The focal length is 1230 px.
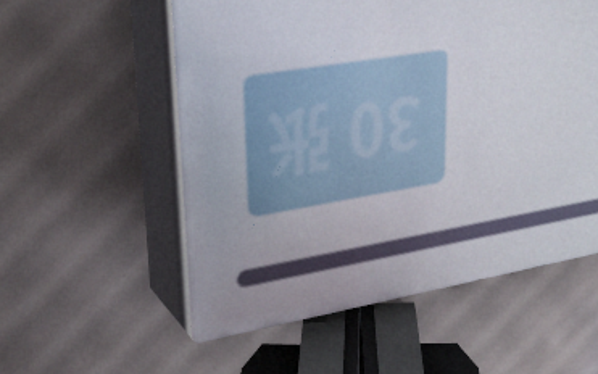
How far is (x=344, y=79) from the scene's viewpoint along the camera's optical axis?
13.5 cm

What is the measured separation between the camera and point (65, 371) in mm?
182

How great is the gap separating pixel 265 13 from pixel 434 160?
29 millimetres

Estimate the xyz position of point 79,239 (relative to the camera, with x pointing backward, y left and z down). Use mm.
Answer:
(-176, 31, 7)

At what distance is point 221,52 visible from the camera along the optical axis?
128 mm

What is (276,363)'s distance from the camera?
0.475 feet

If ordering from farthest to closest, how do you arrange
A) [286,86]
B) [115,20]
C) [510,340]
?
1. [510,340]
2. [115,20]
3. [286,86]

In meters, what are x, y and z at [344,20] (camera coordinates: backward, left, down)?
(-0.133, -0.005, -0.018)

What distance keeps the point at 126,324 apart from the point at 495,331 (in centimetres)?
6.4

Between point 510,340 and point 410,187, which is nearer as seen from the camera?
point 410,187

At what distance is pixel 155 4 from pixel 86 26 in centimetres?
3.7

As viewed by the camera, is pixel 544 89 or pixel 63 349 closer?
pixel 544 89

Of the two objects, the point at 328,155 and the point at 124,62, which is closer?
the point at 328,155

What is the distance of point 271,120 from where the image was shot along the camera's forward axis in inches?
5.24

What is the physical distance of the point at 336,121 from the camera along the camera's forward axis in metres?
0.137

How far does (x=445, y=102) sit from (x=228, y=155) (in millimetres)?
27

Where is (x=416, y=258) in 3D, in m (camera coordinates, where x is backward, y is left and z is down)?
(-0.147, -0.014, 0.009)

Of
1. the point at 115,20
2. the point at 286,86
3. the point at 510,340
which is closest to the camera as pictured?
the point at 286,86

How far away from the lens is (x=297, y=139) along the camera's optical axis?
135 millimetres

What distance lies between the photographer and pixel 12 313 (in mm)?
176

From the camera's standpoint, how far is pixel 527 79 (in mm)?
146

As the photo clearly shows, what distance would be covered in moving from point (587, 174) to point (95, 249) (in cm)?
7.0
